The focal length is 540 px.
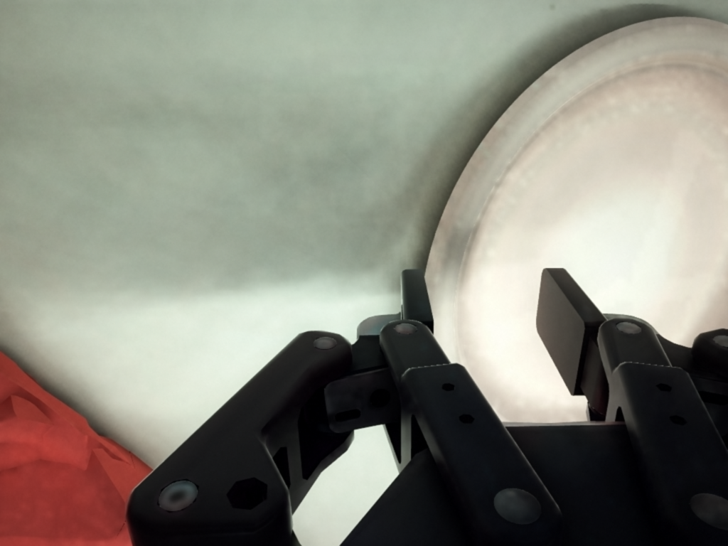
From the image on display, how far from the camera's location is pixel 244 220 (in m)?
0.160

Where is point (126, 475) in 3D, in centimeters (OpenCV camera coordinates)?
(-6.9, 5.9, 15.8)

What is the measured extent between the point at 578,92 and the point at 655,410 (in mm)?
110

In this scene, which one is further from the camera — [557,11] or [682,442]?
[557,11]

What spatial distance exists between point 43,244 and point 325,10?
0.321 feet

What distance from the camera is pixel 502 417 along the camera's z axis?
0.210 m

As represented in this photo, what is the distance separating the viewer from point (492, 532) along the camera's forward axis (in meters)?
0.068

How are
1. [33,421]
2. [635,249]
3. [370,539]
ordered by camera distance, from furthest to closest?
[635,249], [33,421], [370,539]

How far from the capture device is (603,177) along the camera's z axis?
196 mm

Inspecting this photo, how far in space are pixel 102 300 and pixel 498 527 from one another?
12.7 cm

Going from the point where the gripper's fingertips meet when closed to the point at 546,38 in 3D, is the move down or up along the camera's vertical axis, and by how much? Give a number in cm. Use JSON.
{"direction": "up", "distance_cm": 8.1}

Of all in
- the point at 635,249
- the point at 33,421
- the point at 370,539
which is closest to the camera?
the point at 370,539

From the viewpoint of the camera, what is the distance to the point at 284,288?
0.564ft

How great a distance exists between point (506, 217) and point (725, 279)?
0.121 metres

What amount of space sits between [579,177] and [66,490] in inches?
7.39

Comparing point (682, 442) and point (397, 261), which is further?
point (397, 261)

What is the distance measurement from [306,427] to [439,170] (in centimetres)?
9.2

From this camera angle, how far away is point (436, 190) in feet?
0.583

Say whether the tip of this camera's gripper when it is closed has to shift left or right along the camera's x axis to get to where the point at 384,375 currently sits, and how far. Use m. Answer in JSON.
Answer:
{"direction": "left", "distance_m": 0.032}

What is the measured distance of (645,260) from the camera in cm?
21.8

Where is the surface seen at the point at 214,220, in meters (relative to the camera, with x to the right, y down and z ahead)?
(-0.043, -0.015, 0.157)

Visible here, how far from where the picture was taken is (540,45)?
0.564 ft

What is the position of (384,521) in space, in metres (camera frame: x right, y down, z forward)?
(0.003, 0.036, 0.078)

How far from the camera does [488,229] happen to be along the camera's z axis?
0.608 ft

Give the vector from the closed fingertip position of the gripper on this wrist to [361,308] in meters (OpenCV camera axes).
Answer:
(-0.037, 0.005, 0.013)

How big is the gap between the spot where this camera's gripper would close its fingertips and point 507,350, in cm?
4.9
